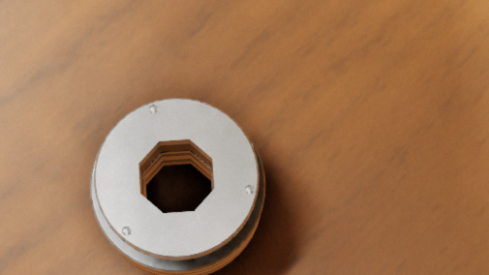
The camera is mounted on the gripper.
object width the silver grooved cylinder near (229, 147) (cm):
3
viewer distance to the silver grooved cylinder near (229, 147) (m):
0.13
